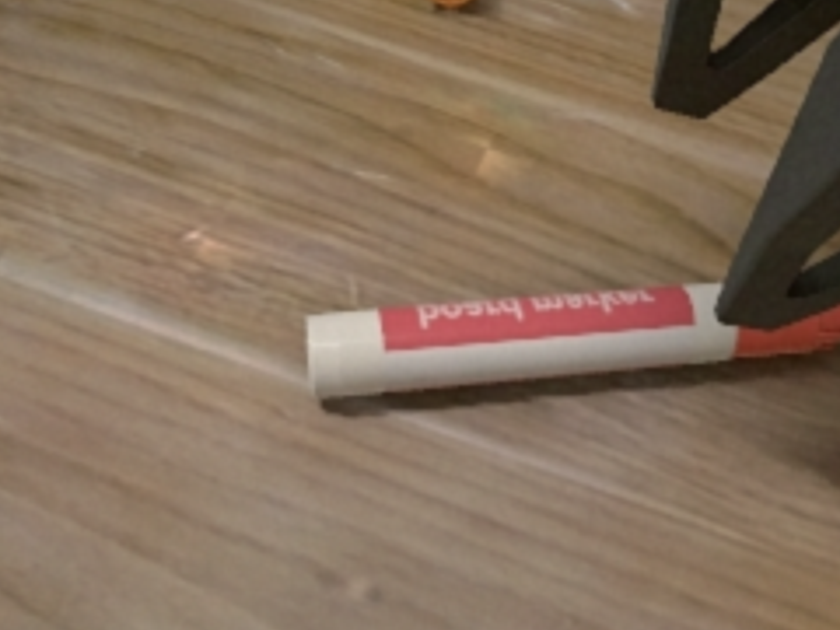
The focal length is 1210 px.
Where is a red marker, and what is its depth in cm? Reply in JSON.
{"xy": [509, 323], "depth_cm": 26.1}
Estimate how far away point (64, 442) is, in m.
0.250
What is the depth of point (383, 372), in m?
0.255
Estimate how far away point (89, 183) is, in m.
0.289
